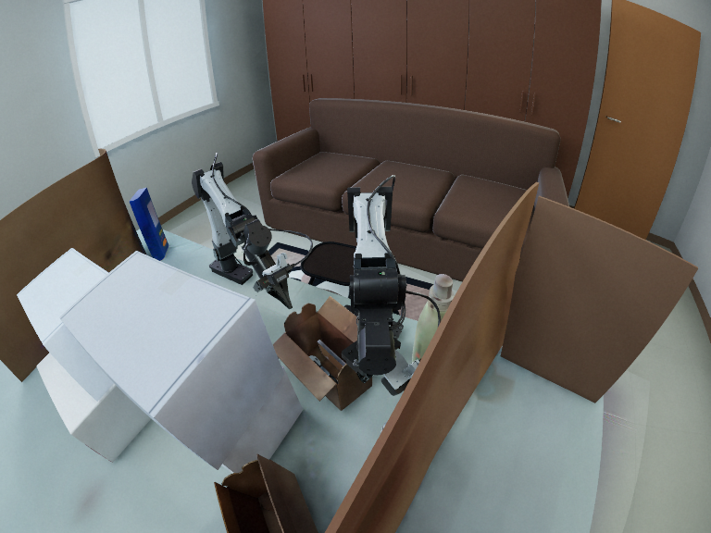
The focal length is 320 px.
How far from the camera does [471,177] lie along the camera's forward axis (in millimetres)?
2021

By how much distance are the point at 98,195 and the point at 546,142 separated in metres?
2.374

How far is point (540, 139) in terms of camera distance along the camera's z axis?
1.682 meters

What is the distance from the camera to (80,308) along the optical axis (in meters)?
0.443

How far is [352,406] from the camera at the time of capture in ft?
2.508

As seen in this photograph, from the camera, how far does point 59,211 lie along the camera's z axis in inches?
31.50

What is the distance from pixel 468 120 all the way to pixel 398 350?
164.4 centimetres

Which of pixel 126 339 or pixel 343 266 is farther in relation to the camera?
pixel 343 266

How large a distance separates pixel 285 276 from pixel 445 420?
491 mm

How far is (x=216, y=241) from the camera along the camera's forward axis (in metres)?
1.045

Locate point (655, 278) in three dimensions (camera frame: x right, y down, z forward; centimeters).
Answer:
(61.4, 2.6, 45.0)

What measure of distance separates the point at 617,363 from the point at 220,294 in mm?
899

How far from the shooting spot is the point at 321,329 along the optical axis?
875 mm

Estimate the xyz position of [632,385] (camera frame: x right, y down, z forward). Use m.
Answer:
(1.455, 0.624, 1.153)

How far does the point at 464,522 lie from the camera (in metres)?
0.509

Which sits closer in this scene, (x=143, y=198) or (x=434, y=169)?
(x=143, y=198)

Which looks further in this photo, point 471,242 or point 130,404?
point 471,242
